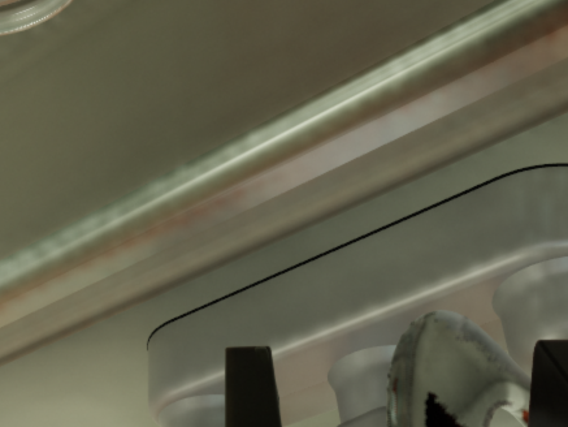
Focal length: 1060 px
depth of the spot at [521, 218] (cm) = 24
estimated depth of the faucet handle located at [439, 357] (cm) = 16
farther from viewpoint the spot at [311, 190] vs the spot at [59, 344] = spot at [59, 344]
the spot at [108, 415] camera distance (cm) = 34
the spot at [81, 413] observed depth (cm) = 34
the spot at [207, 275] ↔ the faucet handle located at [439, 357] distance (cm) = 12
